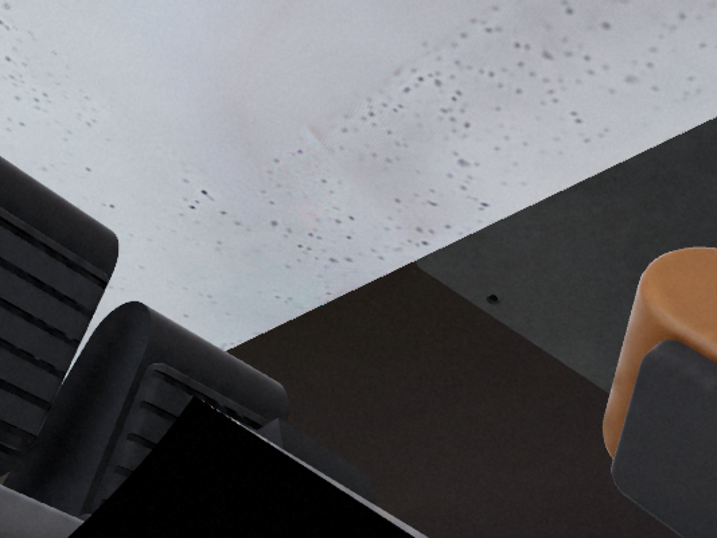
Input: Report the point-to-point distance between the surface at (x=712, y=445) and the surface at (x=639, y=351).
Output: 12 millimetres
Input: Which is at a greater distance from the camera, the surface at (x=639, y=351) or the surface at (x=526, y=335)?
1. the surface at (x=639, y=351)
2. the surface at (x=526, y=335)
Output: 2
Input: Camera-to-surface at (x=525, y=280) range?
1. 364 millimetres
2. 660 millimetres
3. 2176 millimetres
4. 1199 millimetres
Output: 2
